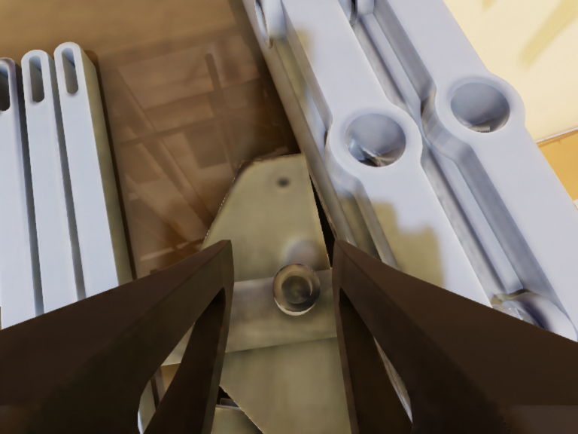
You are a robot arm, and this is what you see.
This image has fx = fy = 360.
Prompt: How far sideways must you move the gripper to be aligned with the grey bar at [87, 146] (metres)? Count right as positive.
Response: -0.090

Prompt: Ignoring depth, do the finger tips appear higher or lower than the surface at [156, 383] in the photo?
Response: Higher

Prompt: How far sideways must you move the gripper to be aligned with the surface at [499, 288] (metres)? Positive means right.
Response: +0.078

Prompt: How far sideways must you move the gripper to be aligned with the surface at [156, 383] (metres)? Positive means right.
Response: -0.052

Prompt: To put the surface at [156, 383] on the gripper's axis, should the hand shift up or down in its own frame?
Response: down

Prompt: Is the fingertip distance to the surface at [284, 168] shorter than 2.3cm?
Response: No

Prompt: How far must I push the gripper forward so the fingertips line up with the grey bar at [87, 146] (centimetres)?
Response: 7.0

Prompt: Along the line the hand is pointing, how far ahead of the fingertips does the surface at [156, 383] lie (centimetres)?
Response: 0.9

